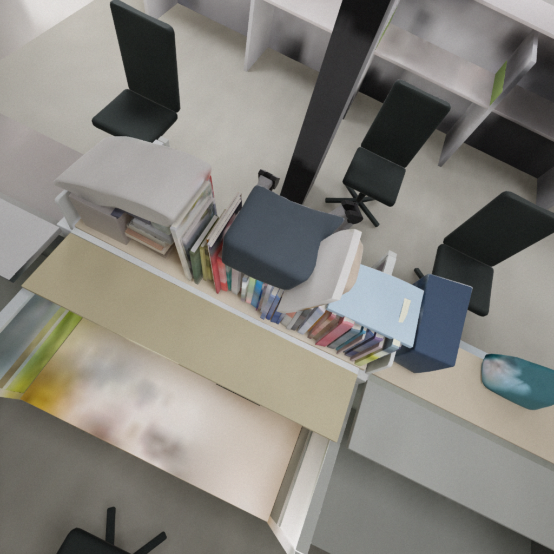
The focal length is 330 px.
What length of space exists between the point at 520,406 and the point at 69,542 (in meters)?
1.943

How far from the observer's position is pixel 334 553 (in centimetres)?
136.6

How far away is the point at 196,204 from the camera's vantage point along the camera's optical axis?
997 mm

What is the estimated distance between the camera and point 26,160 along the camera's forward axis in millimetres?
1834

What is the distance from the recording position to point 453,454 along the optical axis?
112.8cm

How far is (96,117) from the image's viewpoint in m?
2.375

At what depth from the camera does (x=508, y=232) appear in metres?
2.232

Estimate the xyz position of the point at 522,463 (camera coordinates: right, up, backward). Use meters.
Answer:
(0.875, -0.663, -1.164)

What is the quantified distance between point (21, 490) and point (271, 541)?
4.732 feet

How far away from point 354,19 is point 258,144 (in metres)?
1.758

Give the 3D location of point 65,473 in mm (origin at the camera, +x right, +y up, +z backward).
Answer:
(-1219, -1132, -1887)

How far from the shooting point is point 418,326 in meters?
1.040

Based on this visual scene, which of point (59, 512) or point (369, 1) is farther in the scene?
point (59, 512)

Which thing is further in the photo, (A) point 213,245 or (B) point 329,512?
(B) point 329,512

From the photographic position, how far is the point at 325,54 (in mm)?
1744

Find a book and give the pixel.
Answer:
(181,221)

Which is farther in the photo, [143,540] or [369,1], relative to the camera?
[143,540]

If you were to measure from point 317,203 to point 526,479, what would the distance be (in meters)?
2.433
